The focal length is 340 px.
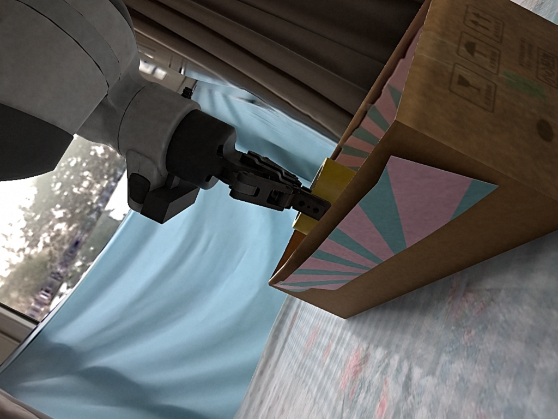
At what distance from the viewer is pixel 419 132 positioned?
0.152 m

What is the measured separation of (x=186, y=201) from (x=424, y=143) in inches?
11.70

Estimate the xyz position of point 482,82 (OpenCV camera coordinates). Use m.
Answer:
(0.109, -0.068, 0.182)

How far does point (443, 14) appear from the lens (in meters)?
0.203

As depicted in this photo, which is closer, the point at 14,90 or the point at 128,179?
the point at 14,90

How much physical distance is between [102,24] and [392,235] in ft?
0.880

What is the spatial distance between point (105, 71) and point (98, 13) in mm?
42

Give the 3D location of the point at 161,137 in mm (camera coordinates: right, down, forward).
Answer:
(-113, -69, 327)

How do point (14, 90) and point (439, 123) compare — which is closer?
point (439, 123)

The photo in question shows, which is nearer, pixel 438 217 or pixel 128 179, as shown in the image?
pixel 438 217

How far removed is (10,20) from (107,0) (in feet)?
0.226

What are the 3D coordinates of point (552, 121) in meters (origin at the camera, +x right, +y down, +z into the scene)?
(0.146, -0.047, 0.182)

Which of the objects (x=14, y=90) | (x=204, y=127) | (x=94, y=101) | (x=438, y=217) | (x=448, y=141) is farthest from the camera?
(x=204, y=127)

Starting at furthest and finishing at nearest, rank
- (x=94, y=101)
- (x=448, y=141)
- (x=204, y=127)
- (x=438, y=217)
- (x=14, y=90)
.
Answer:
(x=204, y=127) → (x=94, y=101) → (x=14, y=90) → (x=438, y=217) → (x=448, y=141)

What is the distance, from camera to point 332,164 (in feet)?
1.245

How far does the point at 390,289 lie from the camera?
0.984 feet

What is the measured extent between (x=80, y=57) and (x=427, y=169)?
0.258 meters

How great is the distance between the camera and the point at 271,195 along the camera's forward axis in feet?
1.156

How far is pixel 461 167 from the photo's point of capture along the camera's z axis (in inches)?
6.29

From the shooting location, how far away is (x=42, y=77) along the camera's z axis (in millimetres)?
240

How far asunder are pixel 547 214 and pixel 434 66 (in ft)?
0.301

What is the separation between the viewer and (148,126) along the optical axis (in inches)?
12.87

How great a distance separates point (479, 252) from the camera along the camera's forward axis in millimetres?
210
